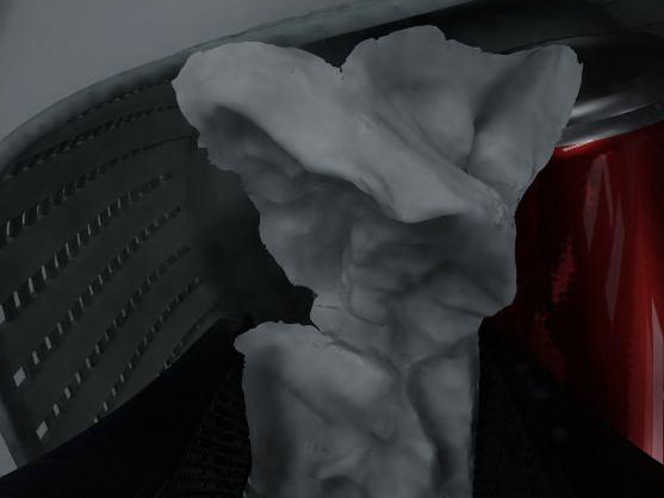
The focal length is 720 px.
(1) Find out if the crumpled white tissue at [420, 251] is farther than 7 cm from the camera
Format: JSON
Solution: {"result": true}
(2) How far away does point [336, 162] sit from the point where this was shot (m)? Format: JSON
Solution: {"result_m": 0.071}
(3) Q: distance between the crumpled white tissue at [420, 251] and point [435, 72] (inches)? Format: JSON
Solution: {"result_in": 0.9}
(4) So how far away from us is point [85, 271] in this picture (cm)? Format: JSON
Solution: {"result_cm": 14.5}
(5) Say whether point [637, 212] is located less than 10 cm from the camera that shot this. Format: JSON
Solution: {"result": false}
